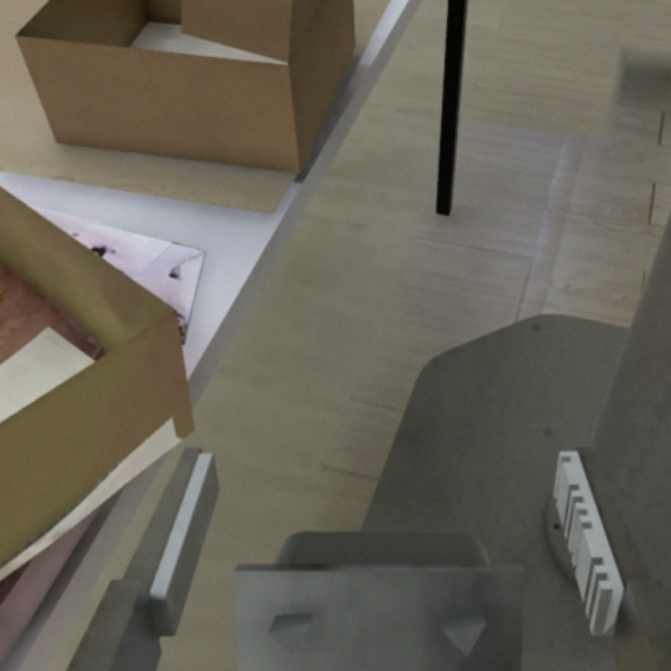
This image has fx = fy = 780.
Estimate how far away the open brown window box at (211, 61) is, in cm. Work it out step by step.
Physical size ≈ 20.3 cm
Edges: (24, 61), (349, 61)
Size in pixels = 349 − 24 = 325 px
Distance from the camera = focal length × physical size / size in pixels = 780 × 20.3 / 325 = 48.7 cm
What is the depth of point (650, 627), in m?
0.125
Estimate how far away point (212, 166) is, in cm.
48.2
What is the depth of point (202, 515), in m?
0.163
